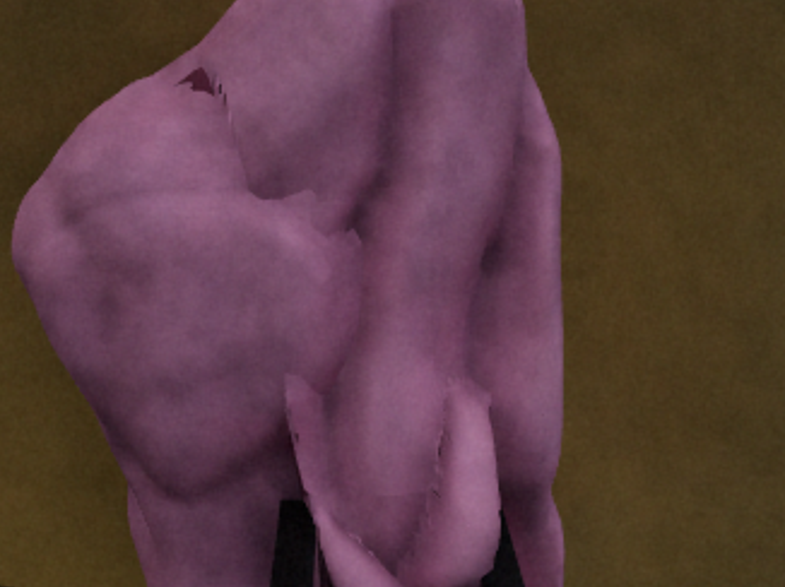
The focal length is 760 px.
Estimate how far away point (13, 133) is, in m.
0.17
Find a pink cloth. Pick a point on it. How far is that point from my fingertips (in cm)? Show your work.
Where the fingertips would meet: pixel (387, 543), depth ≈ 14.0 cm
Pink cloth: pixel (258, 261), depth ≈ 10.7 cm
Ahead = object depth - fingertip depth = 10.7 - 14.0 = -3.3 cm
Right of the fingertips ≈ -2.0 cm
Down from the fingertips ≈ -4.8 cm
Straight-line distance = √(ahead² + right² + down²) = √((-3.3)² + (-2.0)² + (-4.8)²) = 6.2 cm
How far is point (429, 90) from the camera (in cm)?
10.4
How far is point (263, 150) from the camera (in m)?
0.10
